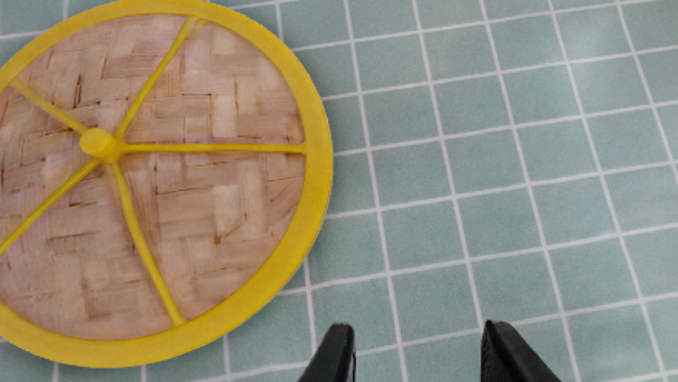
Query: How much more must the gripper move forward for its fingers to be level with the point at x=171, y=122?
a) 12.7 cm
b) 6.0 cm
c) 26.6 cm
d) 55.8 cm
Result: a
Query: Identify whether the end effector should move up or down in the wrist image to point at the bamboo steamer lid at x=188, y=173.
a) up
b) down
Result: a
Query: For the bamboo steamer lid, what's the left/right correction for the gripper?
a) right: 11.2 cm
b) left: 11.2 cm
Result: b
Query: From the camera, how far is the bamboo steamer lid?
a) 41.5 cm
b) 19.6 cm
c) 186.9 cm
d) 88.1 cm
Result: b
